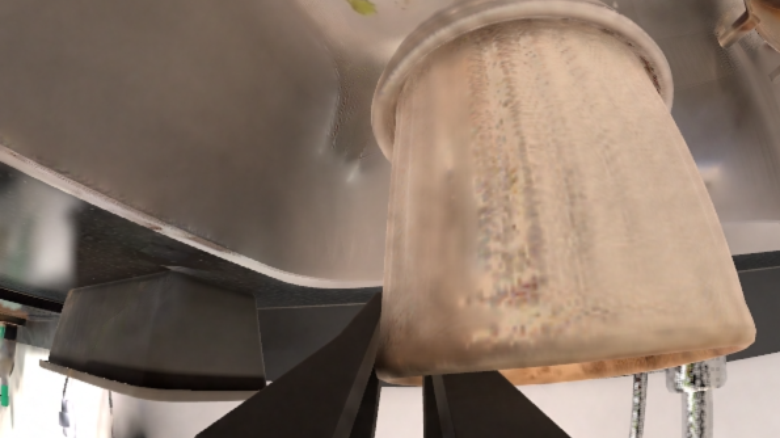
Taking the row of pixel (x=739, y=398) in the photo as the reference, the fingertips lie above it.
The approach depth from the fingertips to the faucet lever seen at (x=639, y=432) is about 1 inch.
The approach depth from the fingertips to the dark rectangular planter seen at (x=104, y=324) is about 5 inches.
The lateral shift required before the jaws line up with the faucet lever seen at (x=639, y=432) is 6 inches right.
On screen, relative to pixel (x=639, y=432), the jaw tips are higher.
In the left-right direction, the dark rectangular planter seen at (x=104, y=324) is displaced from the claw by 12 inches left.
